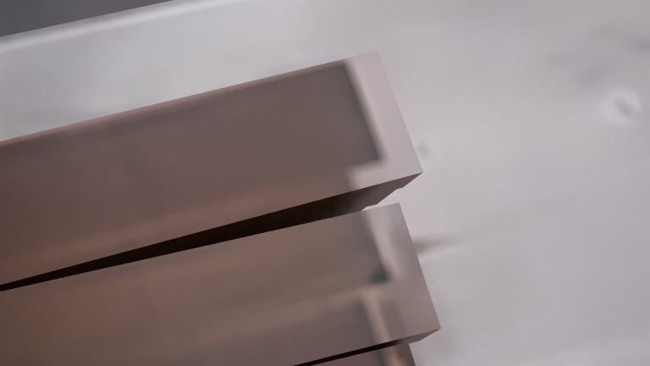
What's the z-distance of pixel (239,199) from the camera?
roughly 33 inches
Range to the brown board at (172,200)?
roughly 33 inches
depth from camera for pixel (289,150)
roughly 33 inches
Checking: how far is pixel (270,152) from my camera right now?
roughly 33 inches
For the log: distance between pixel (190,276) and the brown board at (172,200)?
roughly 1 inch
Depth reading at pixel (289,236)?
roughly 33 inches
Given 70 inches, is pixel (190,276) nearer the camera than that?
yes
